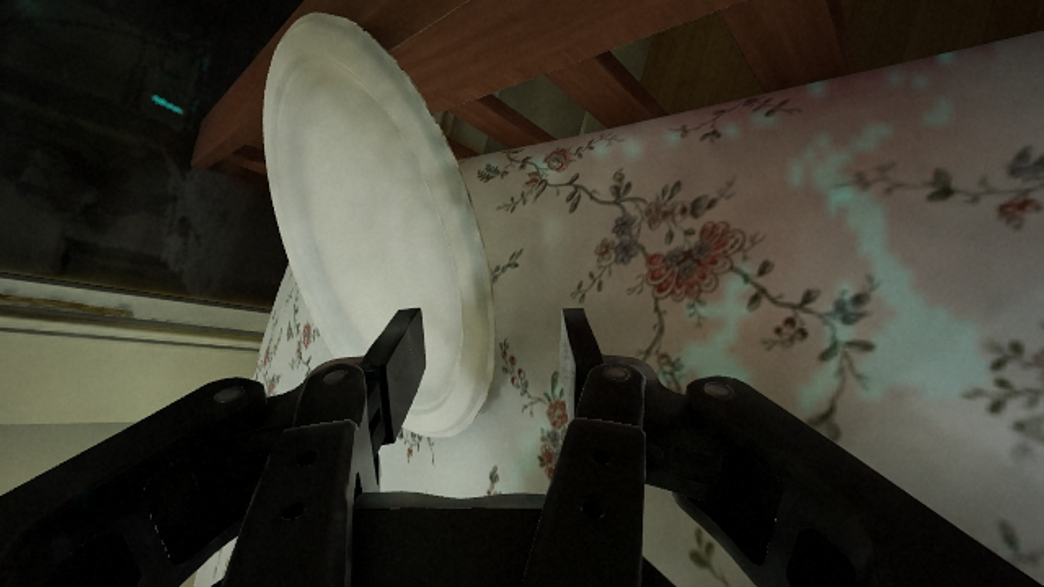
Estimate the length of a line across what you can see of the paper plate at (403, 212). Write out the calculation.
Physical size ≈ 22.9 cm
Edge pixels: (308, 14), (449, 436)
Size in the image = √((449 - 308)² + (436 - 14)²) = 445 px
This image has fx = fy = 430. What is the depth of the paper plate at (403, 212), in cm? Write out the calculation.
Distance = focal length · physical size / size in the image = 430 · 22.9 / 445 = 22.1 cm
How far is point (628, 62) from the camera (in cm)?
116.2
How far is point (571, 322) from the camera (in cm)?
11.7
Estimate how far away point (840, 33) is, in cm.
17.8
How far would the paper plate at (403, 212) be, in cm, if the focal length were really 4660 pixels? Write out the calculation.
Distance = focal length · physical size / size in the image = 4660 · 22.9 / 445 = 239.8 cm
